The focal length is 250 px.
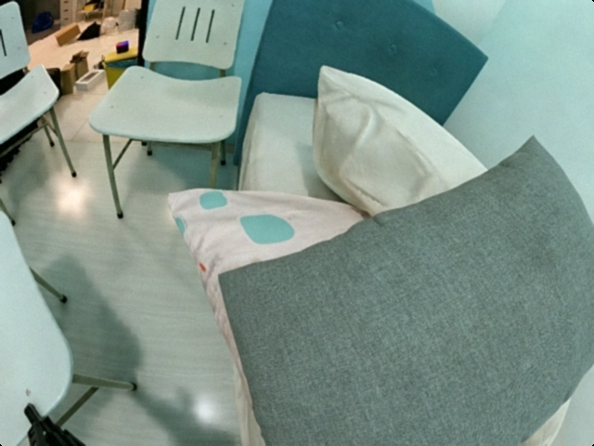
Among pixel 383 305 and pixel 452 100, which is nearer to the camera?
pixel 383 305

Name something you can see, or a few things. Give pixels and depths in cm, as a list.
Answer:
- white chair [158, 111]: 62.3 cm
- white box [85, 85]: 115.3 cm

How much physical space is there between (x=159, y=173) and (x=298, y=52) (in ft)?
2.481

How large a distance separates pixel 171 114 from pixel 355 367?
75.1cm

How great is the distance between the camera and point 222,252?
29.0 cm

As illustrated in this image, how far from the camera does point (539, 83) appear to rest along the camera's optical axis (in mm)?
541

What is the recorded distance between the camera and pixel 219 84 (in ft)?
2.600

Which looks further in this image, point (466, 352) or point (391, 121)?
point (391, 121)

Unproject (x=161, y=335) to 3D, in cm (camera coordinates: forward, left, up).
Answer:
(64.6, 41.0, -34.2)

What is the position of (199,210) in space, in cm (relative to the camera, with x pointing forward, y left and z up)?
(33.2, 13.4, 1.7)

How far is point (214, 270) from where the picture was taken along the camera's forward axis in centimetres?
28.5

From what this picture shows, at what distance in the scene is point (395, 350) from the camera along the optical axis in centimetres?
12.7

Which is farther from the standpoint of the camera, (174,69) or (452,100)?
(452,100)

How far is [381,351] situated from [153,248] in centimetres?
87.0

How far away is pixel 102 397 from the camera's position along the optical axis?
0.459 meters

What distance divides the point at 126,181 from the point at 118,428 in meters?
0.929

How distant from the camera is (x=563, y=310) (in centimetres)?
9.9

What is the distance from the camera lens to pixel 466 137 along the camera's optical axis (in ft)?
3.069
